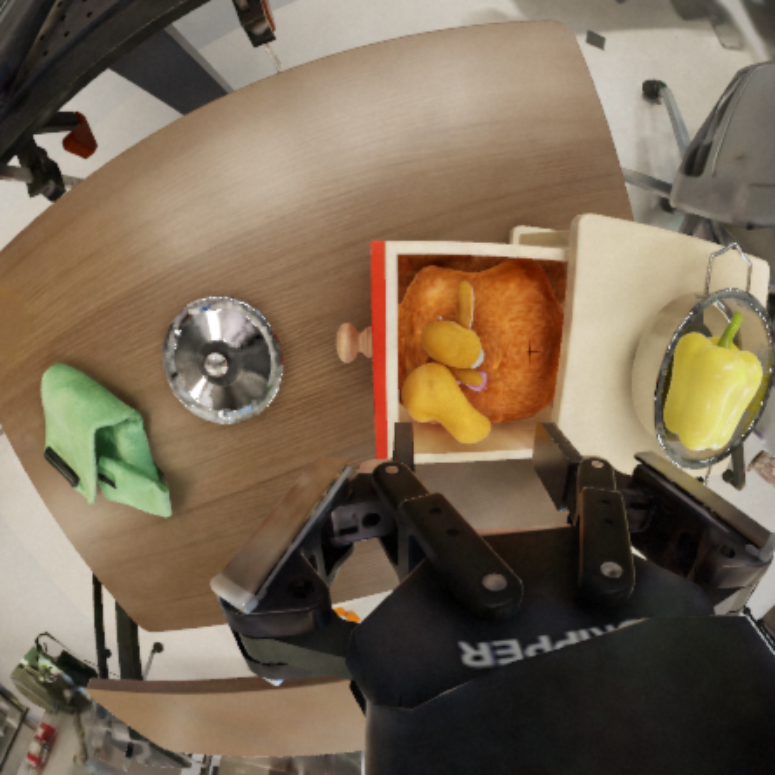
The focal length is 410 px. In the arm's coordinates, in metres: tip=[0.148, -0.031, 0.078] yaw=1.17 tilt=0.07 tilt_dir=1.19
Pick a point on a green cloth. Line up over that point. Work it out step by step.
Green cloth: at (96, 445)
Spot straight below the gripper: (458, 412)
Error right in the image ≈ -0.291 m
Error up in the image ≈ -0.066 m
Image right, in the arm's axes = (cos(yaw), sin(yaw)) = (cos(1.17), sin(1.17)) = (0.390, 0.921)
Image up, in the arm's axes = (-sin(yaw), cos(yaw)) = (-0.921, 0.390)
Move = error right * image right + error up * image up = -0.291 * (0.390, 0.921) + (-0.066) * (-0.921, 0.390) = (-0.053, -0.294) m
New position = tip + move = (0.148, -0.031) + (-0.053, -0.294) = (0.095, -0.325) m
Length of the move = sqrt((-0.053)^2 + (-0.294)^2) = 0.299 m
Lined up already (within 0.02 m)? 0.299 >= 0.02, so no
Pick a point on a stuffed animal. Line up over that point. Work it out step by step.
Stuffed animal: at (430, 386)
Spot straight below the gripper: (458, 412)
Error right in the image ≈ -0.014 m
Error up in the image ≈ 0.012 m
Image right, in the arm's axes = (cos(yaw), sin(yaw)) = (cos(1.17), sin(1.17)) = (0.390, 0.921)
Image up, in the arm's axes = (-sin(yaw), cos(yaw)) = (-0.921, 0.390)
Move = error right * image right + error up * image up = -0.014 * (0.390, 0.921) + 0.012 * (-0.921, 0.390) = (-0.017, -0.008) m
New position = tip + move = (0.148, -0.031) + (-0.017, -0.008) = (0.131, -0.039) m
Length of the move = sqrt((-0.017)^2 + (-0.008)^2) = 0.019 m
Lined up already (within 0.02 m)? 0.019 < 0.02, so yes
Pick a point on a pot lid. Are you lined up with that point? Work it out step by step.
Pot lid: at (206, 356)
Spot straight below the gripper: (458, 412)
Error right in the image ≈ -0.166 m
Error up in the image ≈ 0.007 m
Image right, in the arm's axes = (cos(yaw), sin(yaw)) = (cos(1.17), sin(1.17)) = (0.390, 0.921)
Image up, in the arm's axes = (-sin(yaw), cos(yaw)) = (-0.921, 0.390)
Move = error right * image right + error up * image up = -0.166 * (0.390, 0.921) + 0.007 * (-0.921, 0.390) = (-0.071, -0.150) m
New position = tip + move = (0.148, -0.031) + (-0.071, -0.150) = (0.077, -0.181) m
Length of the move = sqrt((-0.071)^2 + (-0.150)^2) = 0.166 m
Lined up (within 0.02 m)? 0.166 >= 0.02, so no
